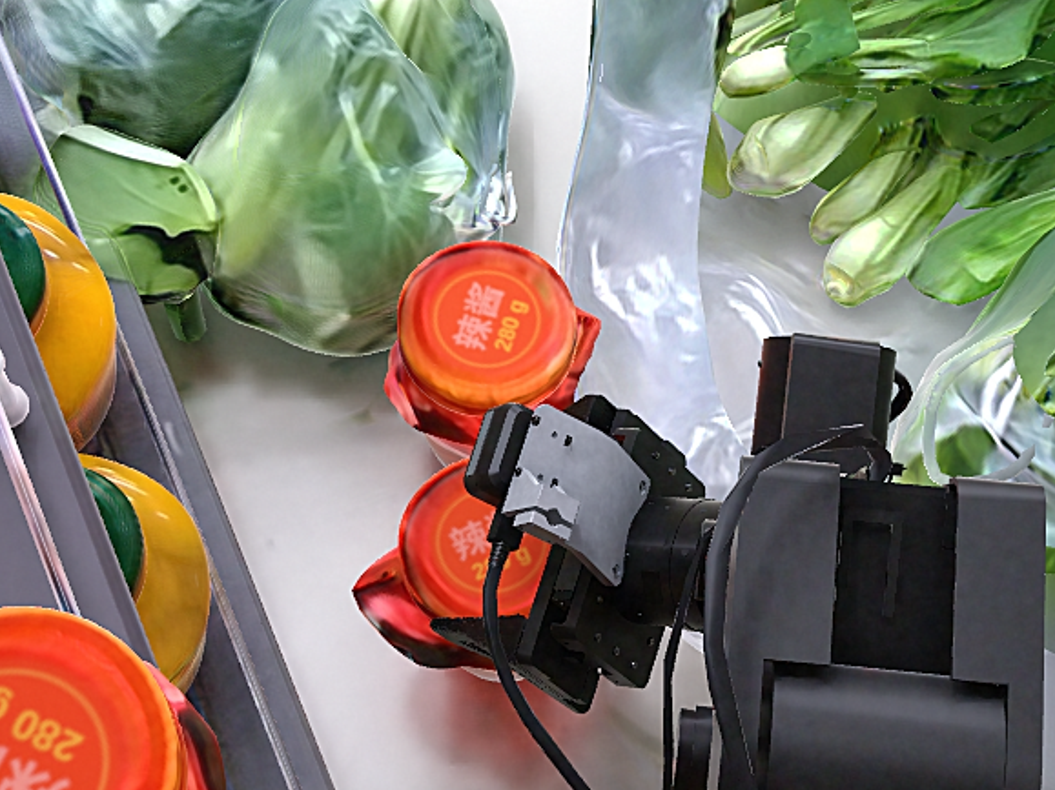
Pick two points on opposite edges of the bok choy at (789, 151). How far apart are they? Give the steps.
Actual size ≈ 7.7 cm
Opposite edges: (727, 172), (865, 126)
Apparent size = √((865 − 727)² + (172 − 126)²) = 145 px
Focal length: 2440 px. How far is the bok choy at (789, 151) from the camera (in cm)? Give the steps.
Distance from the camera = focal length × actual size / apparent size = 2440 × 7.7 / 145 = 129.6 cm
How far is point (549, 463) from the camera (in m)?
1.029
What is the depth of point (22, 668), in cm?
61.7
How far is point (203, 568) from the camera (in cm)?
105.9
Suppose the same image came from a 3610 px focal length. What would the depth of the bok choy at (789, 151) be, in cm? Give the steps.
Distance from the camera = focal length × actual size / apparent size = 3610 × 7.7 / 145 = 191.7 cm
